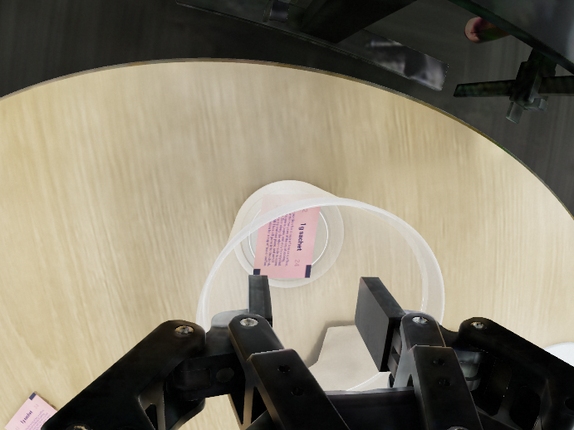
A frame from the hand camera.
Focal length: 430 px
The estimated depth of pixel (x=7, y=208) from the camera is 23 centimetres.
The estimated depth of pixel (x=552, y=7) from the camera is 22 centimetres.
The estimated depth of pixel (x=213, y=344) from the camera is 12 centimetres.
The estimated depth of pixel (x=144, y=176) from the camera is 24 centimetres.
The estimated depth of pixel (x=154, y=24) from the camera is 86 centimetres.
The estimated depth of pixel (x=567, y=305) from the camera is 30 centimetres.
